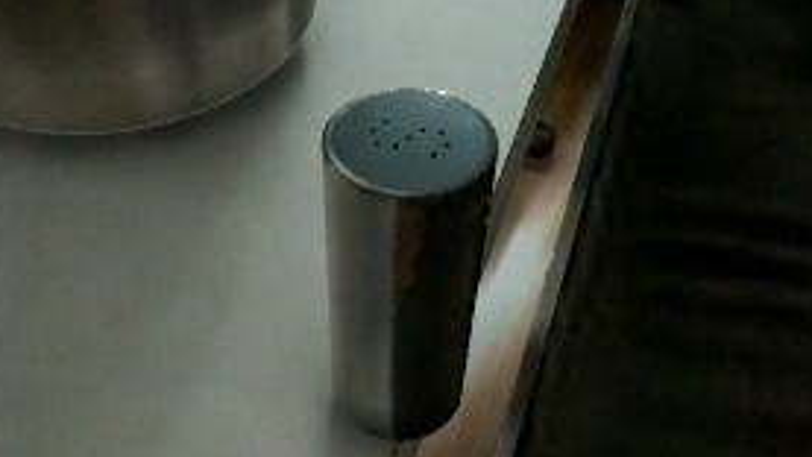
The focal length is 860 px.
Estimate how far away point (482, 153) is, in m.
0.15
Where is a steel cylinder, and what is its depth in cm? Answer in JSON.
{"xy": [411, 174], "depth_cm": 15.0}
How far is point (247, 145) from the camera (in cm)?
28.3
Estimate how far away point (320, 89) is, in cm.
30.3
